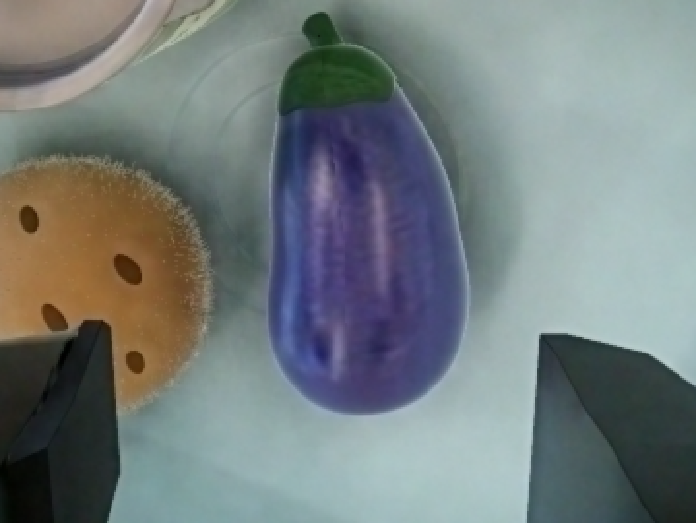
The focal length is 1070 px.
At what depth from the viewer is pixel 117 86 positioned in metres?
0.222

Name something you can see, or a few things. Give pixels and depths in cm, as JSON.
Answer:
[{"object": "orange-brown cookie", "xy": [138, 274], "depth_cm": 20.6}, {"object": "purple eggplant", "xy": [363, 268], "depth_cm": 18.8}]

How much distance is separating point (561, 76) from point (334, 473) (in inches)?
4.05

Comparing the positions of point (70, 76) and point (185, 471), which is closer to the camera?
point (70, 76)

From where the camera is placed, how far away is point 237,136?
0.224m

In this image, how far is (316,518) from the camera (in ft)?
0.821

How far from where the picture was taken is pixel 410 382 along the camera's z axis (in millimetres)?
195

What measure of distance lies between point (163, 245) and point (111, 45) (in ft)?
0.198

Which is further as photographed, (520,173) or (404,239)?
(520,173)

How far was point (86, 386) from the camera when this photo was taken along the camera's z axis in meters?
0.111

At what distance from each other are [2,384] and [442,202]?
106 millimetres

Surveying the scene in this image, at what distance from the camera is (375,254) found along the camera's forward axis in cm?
18.8

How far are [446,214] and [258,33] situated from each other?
54mm

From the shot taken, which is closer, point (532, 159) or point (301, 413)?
point (532, 159)

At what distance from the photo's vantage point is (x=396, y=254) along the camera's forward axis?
0.188 meters

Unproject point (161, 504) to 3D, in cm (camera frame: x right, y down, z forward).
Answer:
(-4.2, 5.6, 24.0)

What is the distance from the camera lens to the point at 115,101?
8.80 inches

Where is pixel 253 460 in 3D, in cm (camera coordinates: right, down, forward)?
(-2.2, 4.7, 24.9)
